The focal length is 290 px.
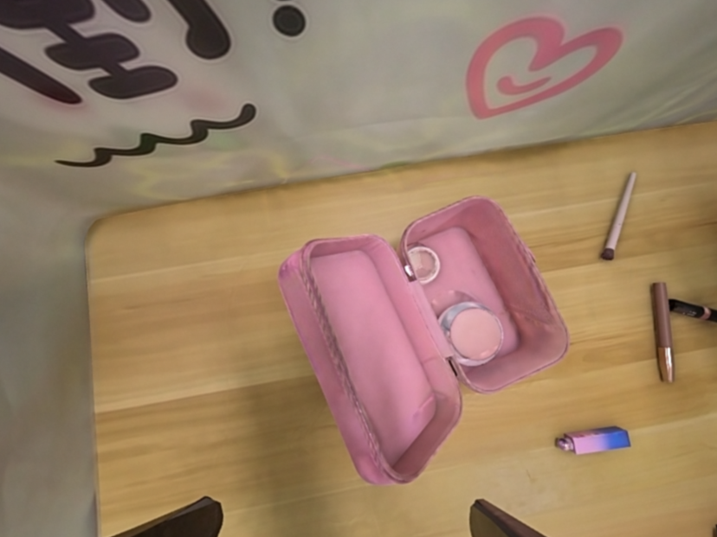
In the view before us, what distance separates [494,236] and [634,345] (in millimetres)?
250

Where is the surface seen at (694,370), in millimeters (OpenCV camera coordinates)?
(443, 135, 346)

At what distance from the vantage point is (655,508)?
320 millimetres

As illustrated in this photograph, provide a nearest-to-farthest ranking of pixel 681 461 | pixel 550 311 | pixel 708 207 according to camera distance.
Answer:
pixel 550 311 → pixel 681 461 → pixel 708 207

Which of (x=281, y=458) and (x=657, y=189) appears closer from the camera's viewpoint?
(x=281, y=458)

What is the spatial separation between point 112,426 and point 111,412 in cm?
1.6

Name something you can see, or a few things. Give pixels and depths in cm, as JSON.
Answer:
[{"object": "slender cosmetic tube", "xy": [666, 367], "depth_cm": 33.9}, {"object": "blue pink gradient lipstick", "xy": [587, 437], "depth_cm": 32.3}, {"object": "pink makeup case", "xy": [399, 424], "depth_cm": 24.6}, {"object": "black lipstick", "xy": [694, 310], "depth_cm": 34.4}, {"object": "makeup brush", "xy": [604, 255], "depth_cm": 37.1}]

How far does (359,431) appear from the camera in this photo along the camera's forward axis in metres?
0.198

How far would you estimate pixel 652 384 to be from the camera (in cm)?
34.6

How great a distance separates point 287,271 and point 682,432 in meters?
0.521

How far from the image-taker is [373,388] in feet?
0.805

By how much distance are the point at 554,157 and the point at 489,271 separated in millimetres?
205

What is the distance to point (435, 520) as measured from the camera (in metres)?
0.334

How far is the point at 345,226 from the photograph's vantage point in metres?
0.411

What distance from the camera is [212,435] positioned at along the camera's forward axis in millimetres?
370

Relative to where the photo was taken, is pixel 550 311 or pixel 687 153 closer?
pixel 550 311

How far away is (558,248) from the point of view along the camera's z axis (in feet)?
1.270

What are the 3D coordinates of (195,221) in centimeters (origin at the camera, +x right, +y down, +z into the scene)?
(-22.3, -6.4, 42.5)
